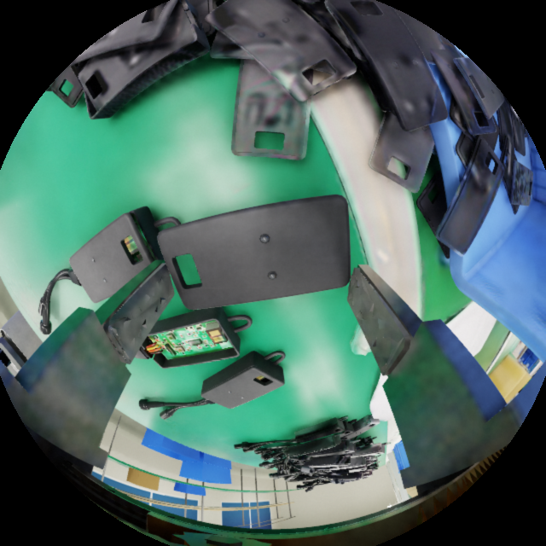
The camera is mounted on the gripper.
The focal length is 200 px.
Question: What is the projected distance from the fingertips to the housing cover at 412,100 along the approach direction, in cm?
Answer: Still 0.7 centimetres.

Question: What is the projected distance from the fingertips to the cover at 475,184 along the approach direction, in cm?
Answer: Still 1.0 centimetres.

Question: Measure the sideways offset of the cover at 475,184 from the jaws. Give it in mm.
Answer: Should be 113 millimetres to the right.

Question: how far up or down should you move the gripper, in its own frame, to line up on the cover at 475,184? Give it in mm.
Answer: Move the gripper 51 millimetres up.

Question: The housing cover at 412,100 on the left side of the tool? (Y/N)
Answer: N

